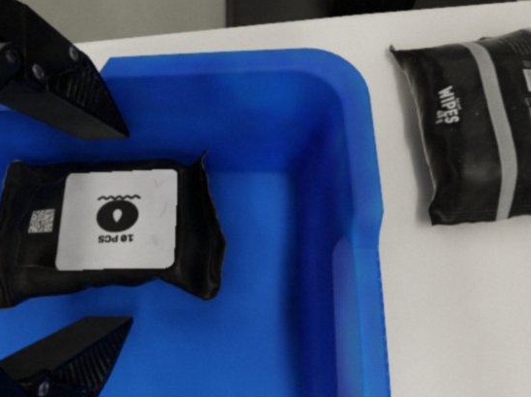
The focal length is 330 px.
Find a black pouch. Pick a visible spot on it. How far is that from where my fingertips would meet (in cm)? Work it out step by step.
Where the fingertips would meet: pixel (127, 227), depth ≈ 19.5 cm
Black pouch: pixel (45, 225), depth ≈ 17.9 cm
Ahead = object depth − fingertip depth = 17.9 − 19.5 = -1.6 cm
Right of the fingertips ≈ -3.9 cm
Down from the fingertips ≈ -0.1 cm
Distance = √(ahead² + right² + down²) = √((-1.6)² + (-3.9)² + (-0.1)²) = 4.2 cm
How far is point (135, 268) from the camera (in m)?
0.168
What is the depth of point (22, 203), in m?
0.192
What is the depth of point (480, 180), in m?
0.171
